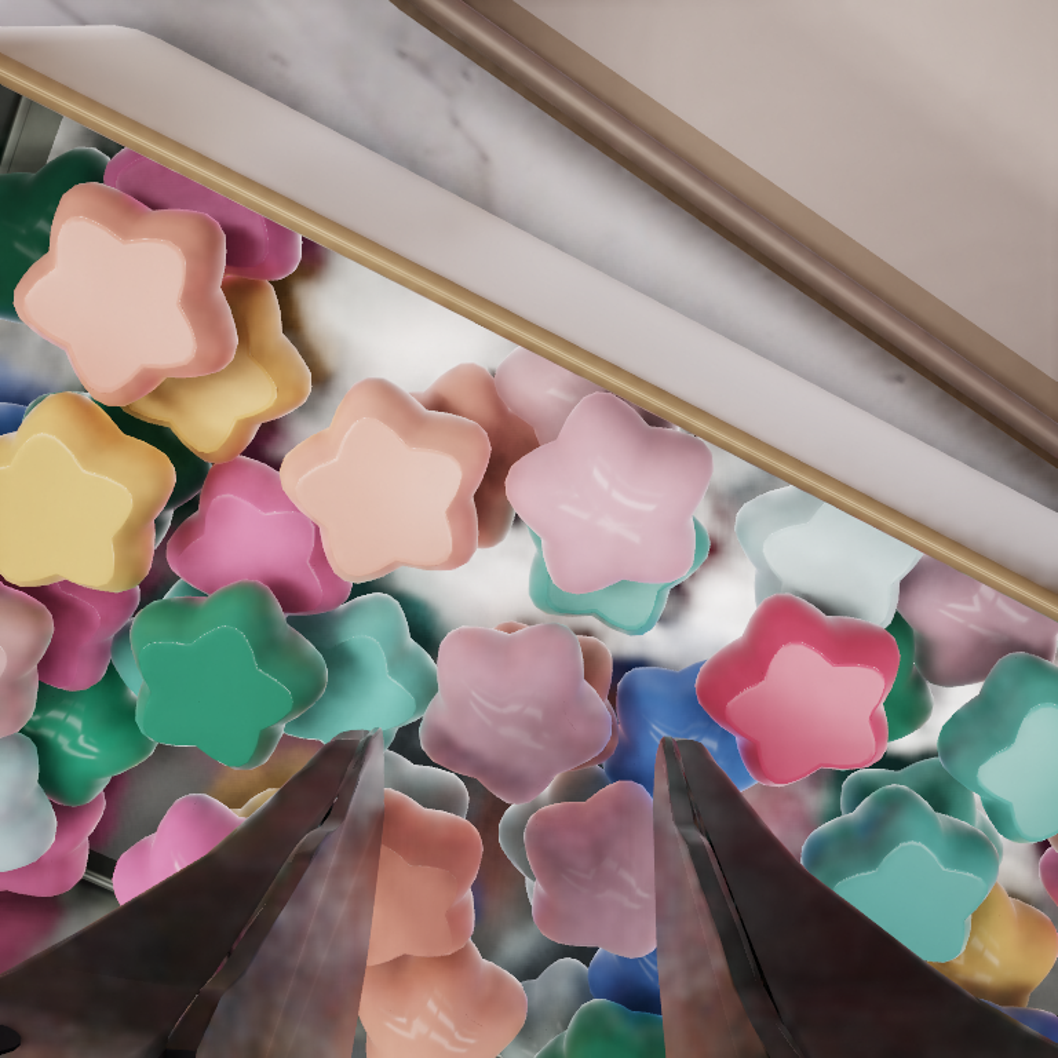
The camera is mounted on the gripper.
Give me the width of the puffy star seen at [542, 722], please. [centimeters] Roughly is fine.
Approx. 2 cm

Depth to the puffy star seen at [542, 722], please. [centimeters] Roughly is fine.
Approx. 15 cm

